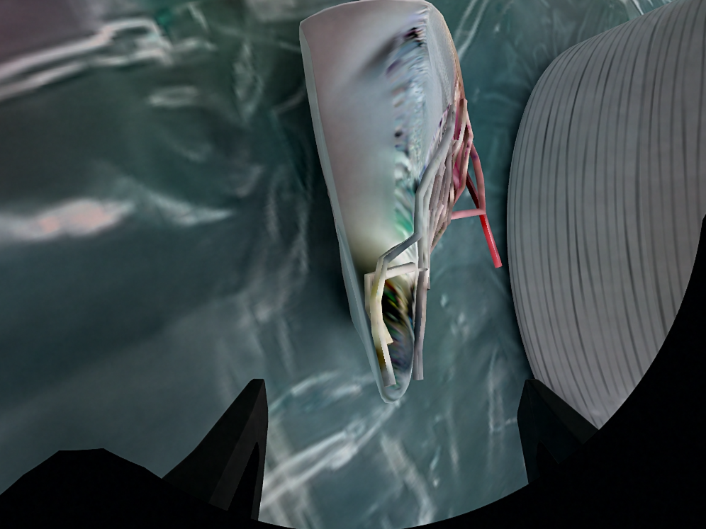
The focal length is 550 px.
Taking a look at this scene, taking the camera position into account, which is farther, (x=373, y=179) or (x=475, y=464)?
(x=475, y=464)

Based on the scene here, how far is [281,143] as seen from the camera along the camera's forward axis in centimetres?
22.9

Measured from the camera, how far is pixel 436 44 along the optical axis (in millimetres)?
211

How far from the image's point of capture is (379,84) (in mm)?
191

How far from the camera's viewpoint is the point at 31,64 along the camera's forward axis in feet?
0.567

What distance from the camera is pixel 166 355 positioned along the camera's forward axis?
0.189m

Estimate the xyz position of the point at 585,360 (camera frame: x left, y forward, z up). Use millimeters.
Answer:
(-119, 284, -49)

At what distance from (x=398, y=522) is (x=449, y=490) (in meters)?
0.035

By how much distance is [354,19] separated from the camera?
19.5cm

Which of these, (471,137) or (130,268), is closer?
(130,268)

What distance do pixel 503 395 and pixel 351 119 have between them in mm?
187

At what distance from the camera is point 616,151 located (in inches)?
10.66

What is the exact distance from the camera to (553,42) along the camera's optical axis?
38.3 centimetres

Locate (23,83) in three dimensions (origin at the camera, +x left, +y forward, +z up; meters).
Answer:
(0.102, 0.171, 0.056)

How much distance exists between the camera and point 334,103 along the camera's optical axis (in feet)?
0.624

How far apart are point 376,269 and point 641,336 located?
0.160m

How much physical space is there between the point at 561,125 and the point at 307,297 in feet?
0.581

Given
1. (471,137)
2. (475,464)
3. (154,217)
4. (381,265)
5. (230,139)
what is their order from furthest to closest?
(475,464) > (471,137) > (230,139) > (154,217) > (381,265)

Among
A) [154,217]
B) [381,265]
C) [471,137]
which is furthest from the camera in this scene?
[471,137]

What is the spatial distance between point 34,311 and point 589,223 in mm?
241

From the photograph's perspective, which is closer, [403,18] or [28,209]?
[28,209]

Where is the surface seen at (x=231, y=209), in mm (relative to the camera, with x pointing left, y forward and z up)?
(47, 211, 21)

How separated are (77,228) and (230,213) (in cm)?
5.4
